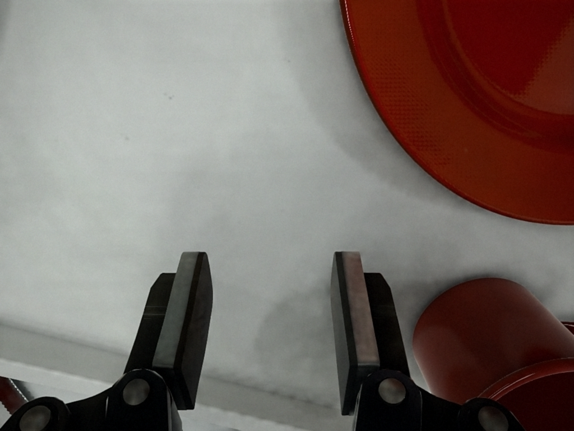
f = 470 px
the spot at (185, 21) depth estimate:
20.4cm.
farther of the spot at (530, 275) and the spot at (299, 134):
The spot at (530, 275).
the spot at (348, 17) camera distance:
18.6cm.
